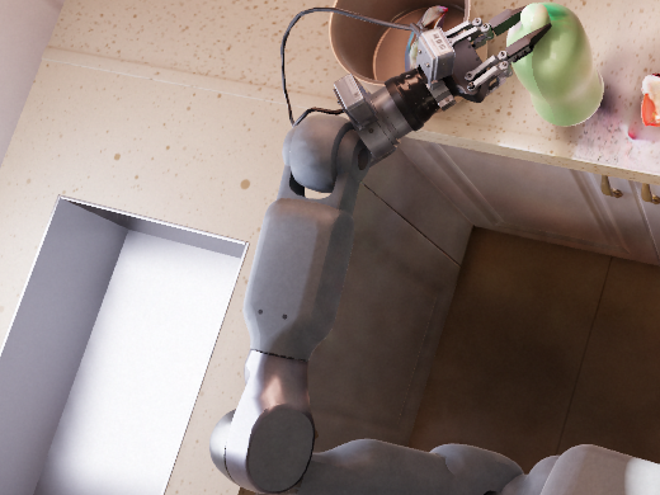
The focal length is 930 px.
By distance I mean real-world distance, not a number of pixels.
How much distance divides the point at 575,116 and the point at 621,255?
752mm

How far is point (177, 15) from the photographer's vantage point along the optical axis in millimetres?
1621

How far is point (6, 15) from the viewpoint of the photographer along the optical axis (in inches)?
64.43

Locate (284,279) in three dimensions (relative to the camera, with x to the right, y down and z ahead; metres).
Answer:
(-0.050, 0.038, 1.088)

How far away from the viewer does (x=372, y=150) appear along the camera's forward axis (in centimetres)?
110.1

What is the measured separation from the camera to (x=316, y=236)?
1.081 meters

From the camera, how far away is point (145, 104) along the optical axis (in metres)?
1.597

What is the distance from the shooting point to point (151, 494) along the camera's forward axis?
1610mm

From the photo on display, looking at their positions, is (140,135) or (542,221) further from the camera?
(542,221)

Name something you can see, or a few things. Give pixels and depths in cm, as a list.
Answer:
- green plastic bottle [547, 70]: 109.4 cm

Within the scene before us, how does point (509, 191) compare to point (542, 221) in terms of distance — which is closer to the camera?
point (509, 191)

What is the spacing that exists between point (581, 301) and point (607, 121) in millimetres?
817

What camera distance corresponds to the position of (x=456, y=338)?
82.71 inches

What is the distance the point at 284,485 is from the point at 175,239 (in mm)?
722

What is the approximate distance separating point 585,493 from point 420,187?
93.8 centimetres

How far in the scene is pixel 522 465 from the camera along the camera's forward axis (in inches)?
77.22

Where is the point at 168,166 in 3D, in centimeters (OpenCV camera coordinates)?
(-25.5, -12.8, 154.4)
